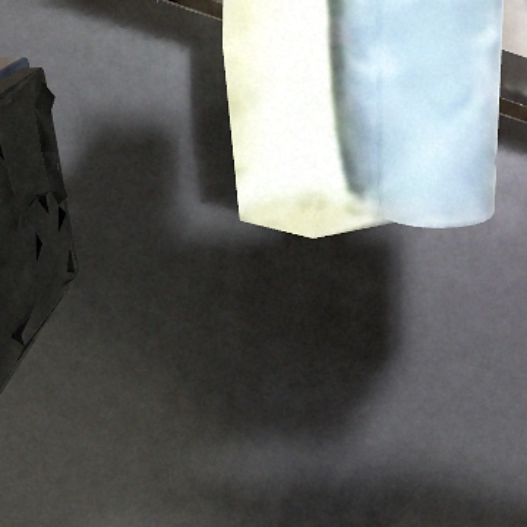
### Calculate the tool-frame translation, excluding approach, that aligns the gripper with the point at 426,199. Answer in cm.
right: 1.2, down: 1.5

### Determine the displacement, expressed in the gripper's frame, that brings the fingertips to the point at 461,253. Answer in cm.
right: 4.1, down: 8.5, forward: 15.5

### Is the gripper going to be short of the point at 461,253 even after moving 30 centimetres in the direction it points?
no

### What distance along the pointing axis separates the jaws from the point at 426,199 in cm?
3.0

